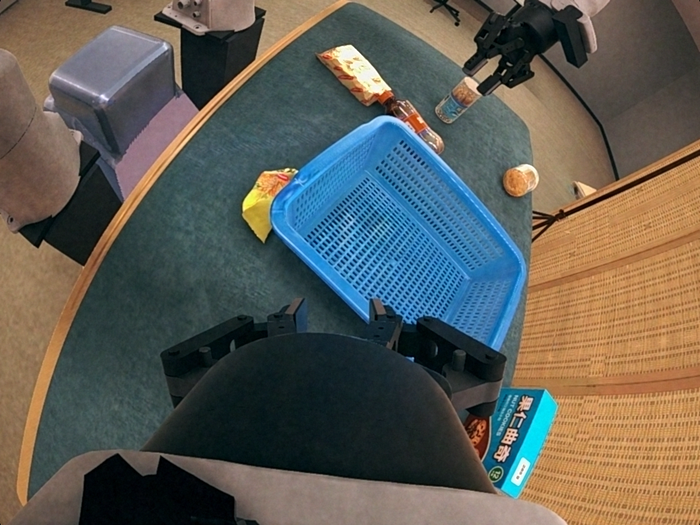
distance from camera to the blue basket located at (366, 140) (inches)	15.5
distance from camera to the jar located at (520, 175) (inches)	23.6
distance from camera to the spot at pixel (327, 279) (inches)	12.2
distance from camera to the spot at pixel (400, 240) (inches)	19.0
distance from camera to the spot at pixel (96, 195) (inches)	14.0
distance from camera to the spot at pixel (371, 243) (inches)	18.1
